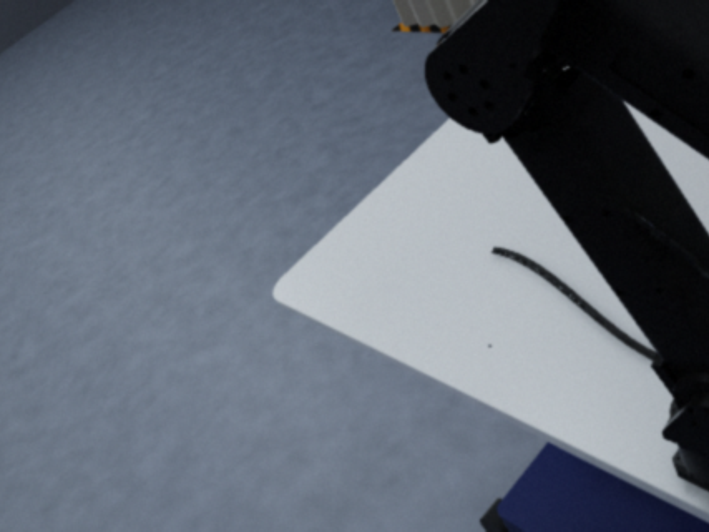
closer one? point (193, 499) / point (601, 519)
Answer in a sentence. The nearer one is point (601, 519).
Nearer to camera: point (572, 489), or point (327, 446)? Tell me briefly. Point (572, 489), by the look of it.
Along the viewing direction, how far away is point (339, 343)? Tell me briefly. About 2.11 metres from the camera.
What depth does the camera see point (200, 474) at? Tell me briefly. Roughly 1.98 metres.
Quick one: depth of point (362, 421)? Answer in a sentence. Its depth is about 1.87 metres.
